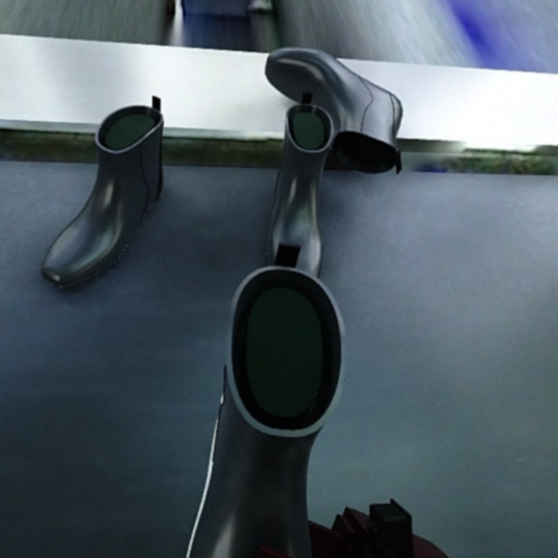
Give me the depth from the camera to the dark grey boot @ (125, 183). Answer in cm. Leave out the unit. 50.0
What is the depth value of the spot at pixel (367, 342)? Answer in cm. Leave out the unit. 52.6
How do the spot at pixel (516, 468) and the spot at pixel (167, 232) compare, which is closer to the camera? spot at pixel (516, 468)
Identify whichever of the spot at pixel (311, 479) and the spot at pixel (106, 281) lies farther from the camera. spot at pixel (106, 281)
